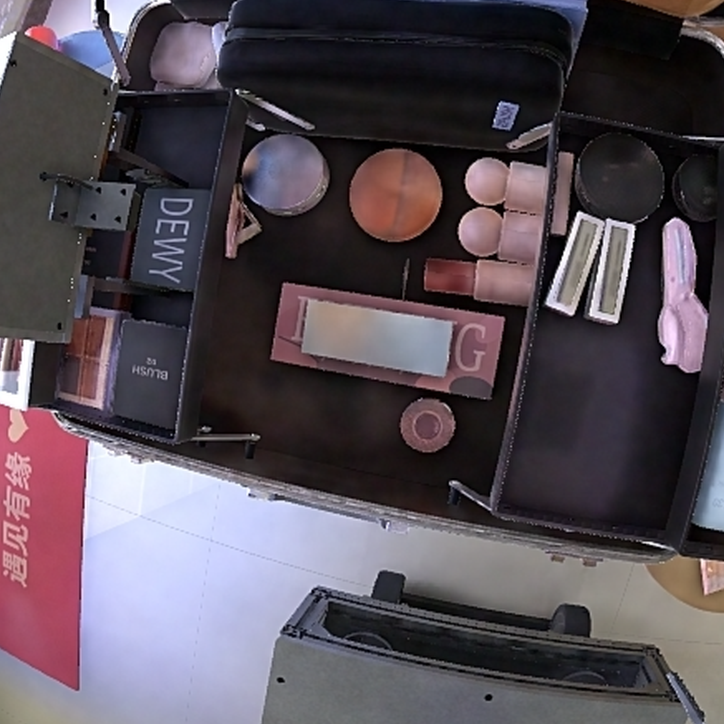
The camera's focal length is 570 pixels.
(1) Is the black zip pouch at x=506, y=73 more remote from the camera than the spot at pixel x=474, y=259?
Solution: Nope
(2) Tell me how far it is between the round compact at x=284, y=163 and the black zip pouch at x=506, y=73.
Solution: Approximately 0.212 m
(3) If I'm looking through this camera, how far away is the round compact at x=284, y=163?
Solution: Approximately 0.469 m
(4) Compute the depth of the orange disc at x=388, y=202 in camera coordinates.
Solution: Approximately 0.461 m
